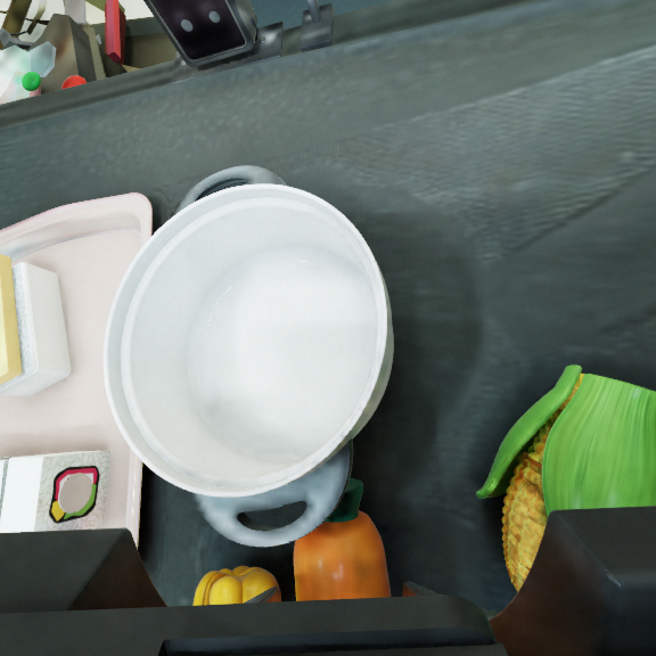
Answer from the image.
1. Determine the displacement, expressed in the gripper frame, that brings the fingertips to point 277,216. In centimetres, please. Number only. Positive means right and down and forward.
(-2.6, -13.0, 6.7)
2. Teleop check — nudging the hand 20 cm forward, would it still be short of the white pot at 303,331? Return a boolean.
False
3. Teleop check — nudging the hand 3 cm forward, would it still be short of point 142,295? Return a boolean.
True
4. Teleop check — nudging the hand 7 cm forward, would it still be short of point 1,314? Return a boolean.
True
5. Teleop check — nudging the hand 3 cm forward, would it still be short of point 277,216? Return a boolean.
True
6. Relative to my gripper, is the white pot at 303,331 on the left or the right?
left
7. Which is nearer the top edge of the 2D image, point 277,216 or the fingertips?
Point 277,216
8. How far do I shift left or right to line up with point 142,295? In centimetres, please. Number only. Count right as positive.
-8.5
